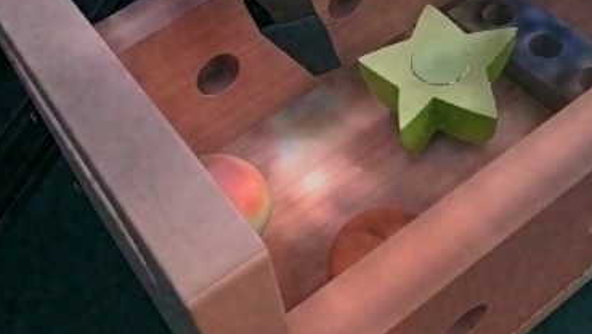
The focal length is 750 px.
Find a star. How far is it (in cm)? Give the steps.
Location: (451, 66)
Edge pixels: (414, 153), (444, 15)
Span in pixels = sqrt((444 - 414)**2 + (153 - 15)**2) = 141 px
Actual span ~ 4.6 cm
Depth = focal length * actual span / span in pixels = 750 * 4.6 / 141 = 24.5 cm
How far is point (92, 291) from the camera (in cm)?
24.2
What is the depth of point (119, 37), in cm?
20.8
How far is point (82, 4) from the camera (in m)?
0.32
